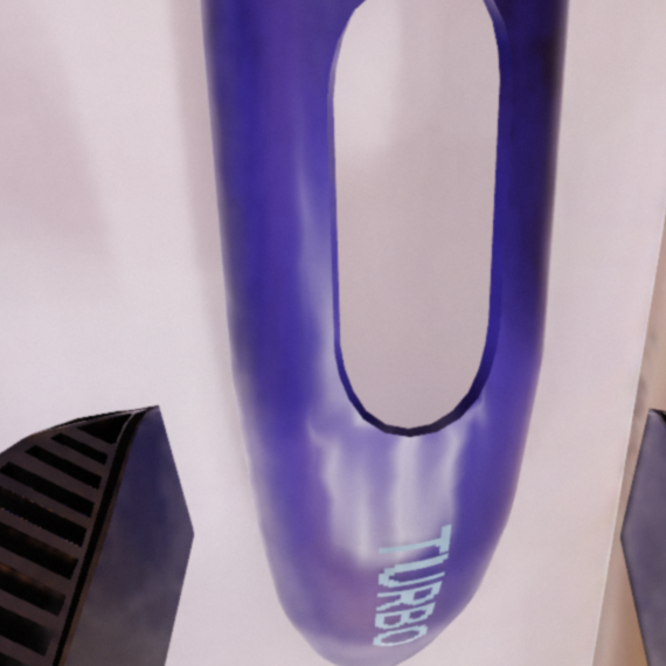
The surface at (x=562, y=439) — depth? Give it in cm.

The camera is 16.1 centimetres from the surface at (x=562, y=439).

The surface at (x=68, y=589) — depth? Give it in cm.

The camera is 8.9 centimetres from the surface at (x=68, y=589).

The surface at (x=132, y=658) — depth? Give it in cm.

The camera is 10.1 centimetres from the surface at (x=132, y=658).

The surface at (x=292, y=381) — depth? Give it in cm.

The camera is 11.7 centimetres from the surface at (x=292, y=381).

The surface at (x=647, y=389) — depth? Give it in cm.

The camera is 16.6 centimetres from the surface at (x=647, y=389).

The surface at (x=102, y=533) — depth? Give it in cm.

The camera is 9.2 centimetres from the surface at (x=102, y=533).

